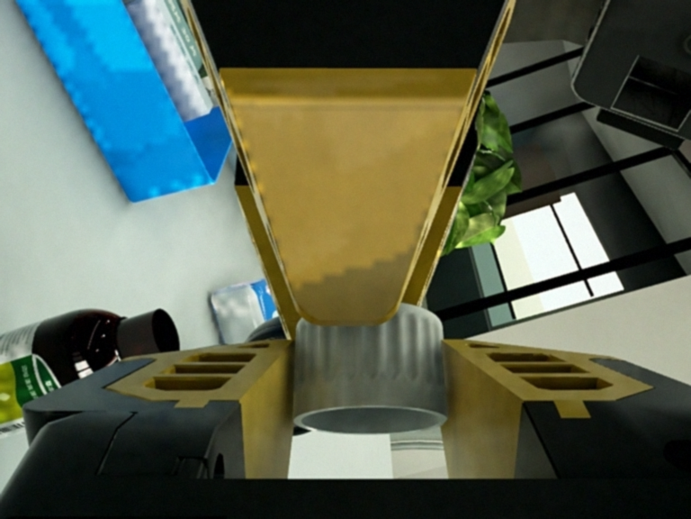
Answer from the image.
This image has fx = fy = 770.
Is the spot at pixel [467, 232] more distant from the camera than 240 centimetres? Format: JSON
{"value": false}

Let me know the depth of the spot at pixel [463, 402]. (in cm) Format: JSON
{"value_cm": 12.8}

Depth to the spot at pixel [170, 223], please. (in cm) Format: JSON
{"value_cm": 69.2}

Which is closer to the camera if you compare the spot at pixel [504, 473] and the spot at pixel [64, 100]? Format: JSON
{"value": "spot at pixel [504, 473]"}

depth of the spot at pixel [136, 50] relative to the spot at pixel [324, 59], how much more
(in cm) Format: JSON
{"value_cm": 44.6}

